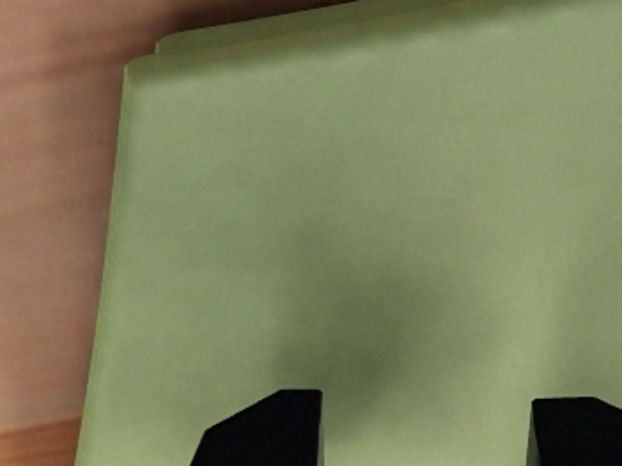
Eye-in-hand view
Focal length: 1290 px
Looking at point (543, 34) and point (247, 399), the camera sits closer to point (543, 34).
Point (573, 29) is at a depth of 4.2in.
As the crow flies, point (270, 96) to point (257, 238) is 0.6in.
